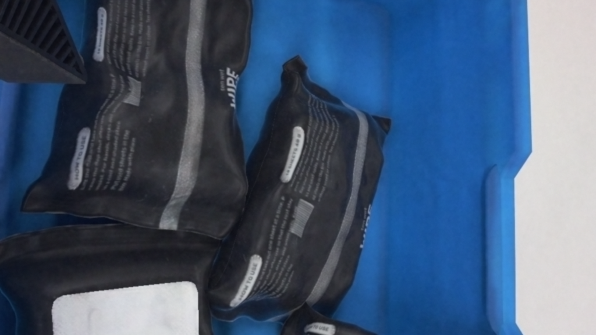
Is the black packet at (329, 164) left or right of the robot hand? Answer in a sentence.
Pretty sure it's right.
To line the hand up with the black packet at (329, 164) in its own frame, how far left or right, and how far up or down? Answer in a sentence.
You'd move 0.086 meters right and 0.030 meters up.
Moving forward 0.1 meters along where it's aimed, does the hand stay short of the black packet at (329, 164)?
no
